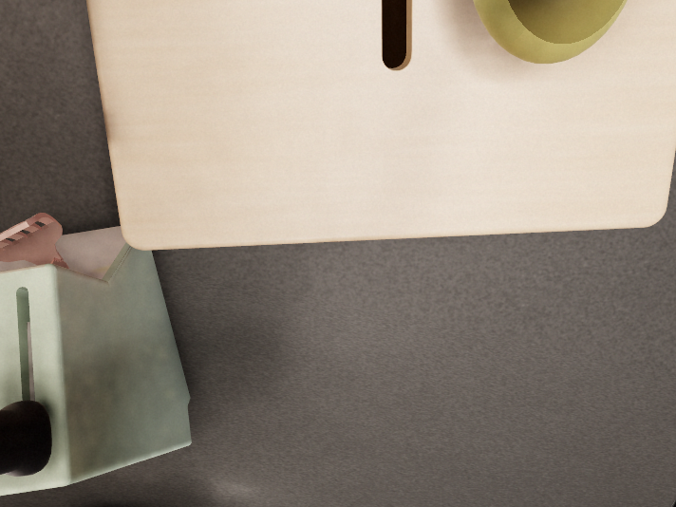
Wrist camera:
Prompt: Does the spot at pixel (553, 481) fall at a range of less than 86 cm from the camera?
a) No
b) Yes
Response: b

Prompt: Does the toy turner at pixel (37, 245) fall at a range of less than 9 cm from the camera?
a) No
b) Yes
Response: a

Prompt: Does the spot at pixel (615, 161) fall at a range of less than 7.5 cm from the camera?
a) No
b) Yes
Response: a

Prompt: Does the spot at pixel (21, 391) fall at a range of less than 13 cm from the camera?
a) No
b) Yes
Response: a

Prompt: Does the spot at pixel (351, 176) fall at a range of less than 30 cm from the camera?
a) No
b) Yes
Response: b

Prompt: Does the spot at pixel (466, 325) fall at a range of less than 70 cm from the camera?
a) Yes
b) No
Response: a

